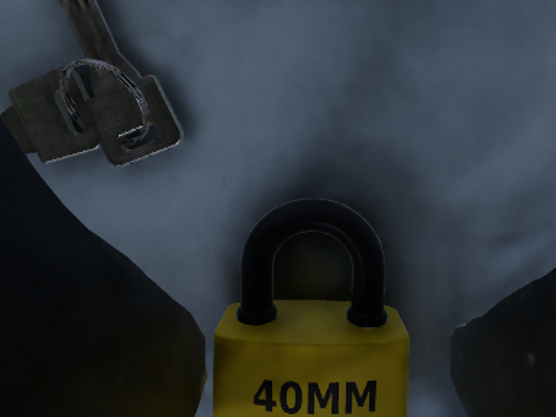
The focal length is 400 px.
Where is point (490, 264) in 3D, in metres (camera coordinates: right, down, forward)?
(0.055, 0.015, 0.099)

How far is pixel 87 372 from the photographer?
0.164 ft

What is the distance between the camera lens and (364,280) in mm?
87

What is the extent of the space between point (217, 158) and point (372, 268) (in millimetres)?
45

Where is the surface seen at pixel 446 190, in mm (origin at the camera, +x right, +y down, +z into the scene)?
(42, -4, 95)

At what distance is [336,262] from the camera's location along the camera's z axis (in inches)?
4.05

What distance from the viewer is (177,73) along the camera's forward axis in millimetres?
94

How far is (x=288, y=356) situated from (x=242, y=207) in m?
0.04

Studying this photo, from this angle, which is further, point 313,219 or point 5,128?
point 313,219

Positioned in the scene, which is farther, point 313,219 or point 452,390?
point 452,390

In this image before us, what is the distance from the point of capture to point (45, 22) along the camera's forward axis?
0.308 feet

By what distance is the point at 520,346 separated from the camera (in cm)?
6.3

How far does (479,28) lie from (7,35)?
0.11 metres

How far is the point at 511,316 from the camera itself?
6.6cm

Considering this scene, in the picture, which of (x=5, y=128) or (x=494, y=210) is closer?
(x=5, y=128)

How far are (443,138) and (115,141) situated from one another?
0.08 meters

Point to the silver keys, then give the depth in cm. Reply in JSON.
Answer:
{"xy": [102, 125], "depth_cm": 9.5}

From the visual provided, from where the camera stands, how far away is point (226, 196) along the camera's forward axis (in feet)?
0.33
